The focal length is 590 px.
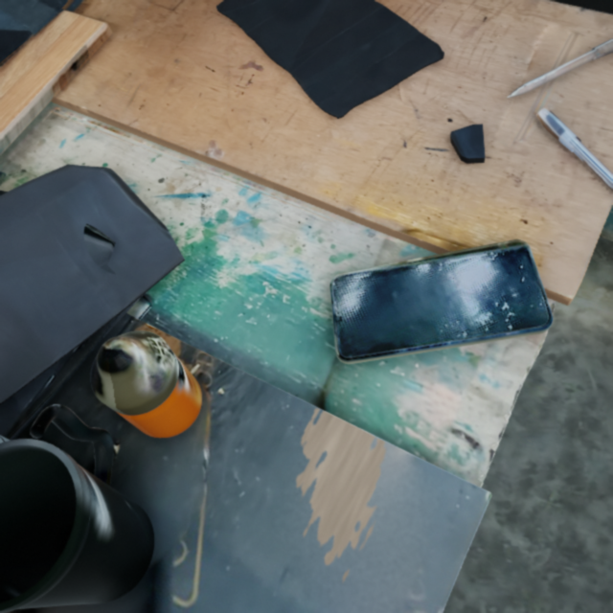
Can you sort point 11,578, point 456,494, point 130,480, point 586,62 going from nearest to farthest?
point 11,578 < point 456,494 < point 130,480 < point 586,62

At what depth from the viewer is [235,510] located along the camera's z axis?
0.41 meters

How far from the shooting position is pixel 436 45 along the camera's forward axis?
0.58 metres

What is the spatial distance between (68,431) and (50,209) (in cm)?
23.8

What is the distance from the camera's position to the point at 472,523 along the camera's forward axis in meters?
0.38

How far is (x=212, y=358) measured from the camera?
471 millimetres

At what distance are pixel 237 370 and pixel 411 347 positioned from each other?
0.444ft

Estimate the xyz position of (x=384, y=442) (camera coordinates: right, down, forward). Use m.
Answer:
(0.055, 0.096, 0.418)

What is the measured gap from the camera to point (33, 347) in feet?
1.54

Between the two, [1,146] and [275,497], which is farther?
[1,146]

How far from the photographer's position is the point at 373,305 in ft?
1.52

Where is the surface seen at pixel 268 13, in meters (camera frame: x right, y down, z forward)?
(-0.041, -0.315, 0.640)

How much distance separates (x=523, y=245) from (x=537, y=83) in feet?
0.59

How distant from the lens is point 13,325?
47.9 centimetres

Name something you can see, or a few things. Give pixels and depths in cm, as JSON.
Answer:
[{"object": "black cup", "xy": [93, 527], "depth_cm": 31.6}, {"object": "small dark angular block", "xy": [473, 151], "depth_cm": 51.7}, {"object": "wooden board", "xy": [34, 84], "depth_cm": 62.8}, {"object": "smartphone", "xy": [385, 328], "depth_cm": 45.4}, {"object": "dark grey sheet", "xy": [366, 62], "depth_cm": 58.7}]

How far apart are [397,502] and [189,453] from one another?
0.503 ft

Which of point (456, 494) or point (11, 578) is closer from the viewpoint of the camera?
point (11, 578)

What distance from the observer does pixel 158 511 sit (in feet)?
1.37
